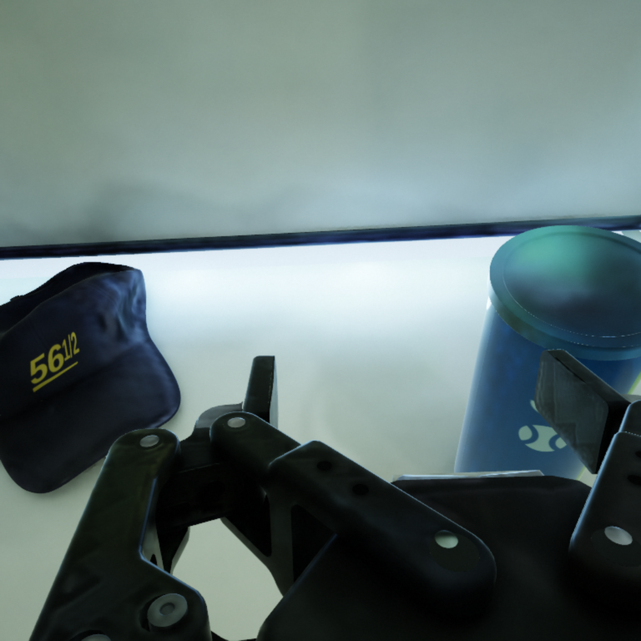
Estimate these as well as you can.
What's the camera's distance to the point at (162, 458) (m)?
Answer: 0.101
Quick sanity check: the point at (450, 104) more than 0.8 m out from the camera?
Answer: No
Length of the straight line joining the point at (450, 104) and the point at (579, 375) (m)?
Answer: 0.356
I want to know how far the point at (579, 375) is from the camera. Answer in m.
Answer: 0.139
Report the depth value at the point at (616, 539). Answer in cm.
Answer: 7.3
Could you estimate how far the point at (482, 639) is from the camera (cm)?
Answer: 6.5
